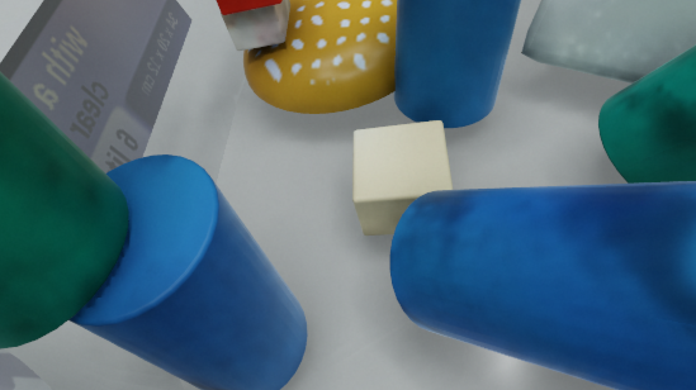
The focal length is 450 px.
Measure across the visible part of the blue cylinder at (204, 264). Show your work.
Actual size ≈ 2.8 cm
Edges: (153, 364), (234, 209)
Apparent size = √((234 - 153)² + (364 - 209)²) = 175 px
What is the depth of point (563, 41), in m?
0.115
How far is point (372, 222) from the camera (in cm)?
10.8
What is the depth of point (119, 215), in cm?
6.4
